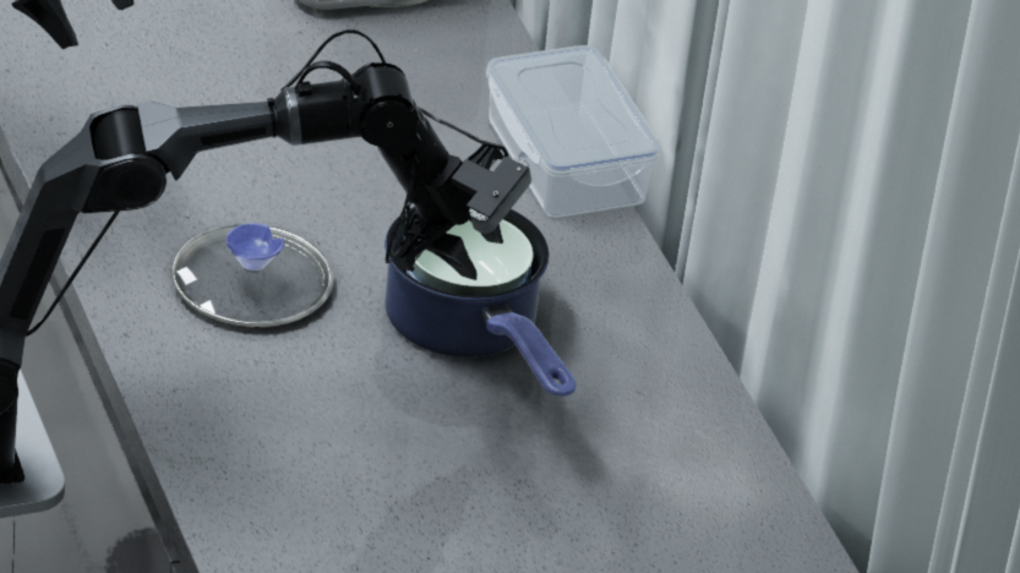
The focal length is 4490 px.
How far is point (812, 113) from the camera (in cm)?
437.7
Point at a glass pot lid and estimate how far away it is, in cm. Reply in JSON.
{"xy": [203, 268], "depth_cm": 465.0}
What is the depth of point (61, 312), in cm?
480.9
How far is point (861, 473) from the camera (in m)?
4.447
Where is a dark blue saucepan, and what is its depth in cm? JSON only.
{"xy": [412, 311], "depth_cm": 458.7}
